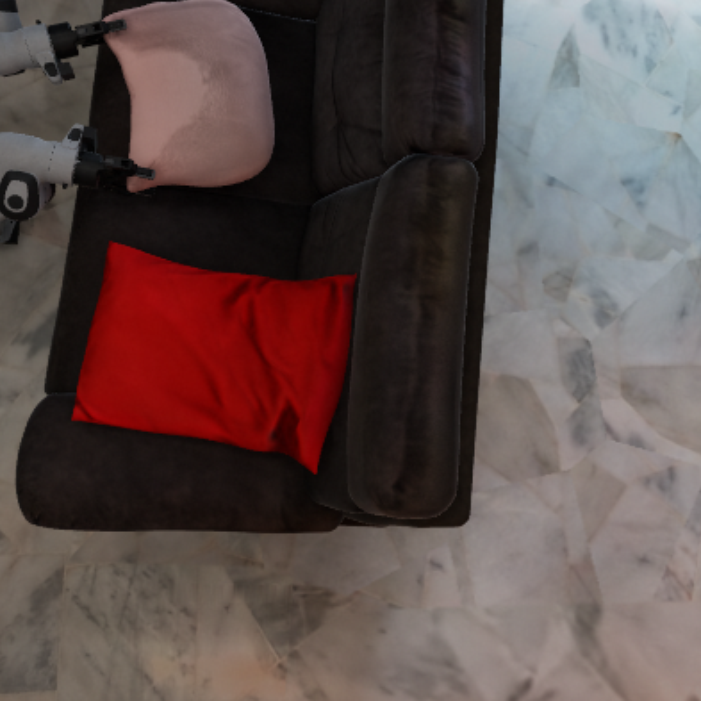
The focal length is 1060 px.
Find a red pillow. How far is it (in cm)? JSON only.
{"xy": [222, 330], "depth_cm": 223.2}
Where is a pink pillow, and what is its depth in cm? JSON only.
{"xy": [200, 52], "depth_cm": 227.1}
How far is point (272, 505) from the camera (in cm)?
221.2
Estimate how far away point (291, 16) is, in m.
2.580
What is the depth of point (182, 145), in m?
2.252
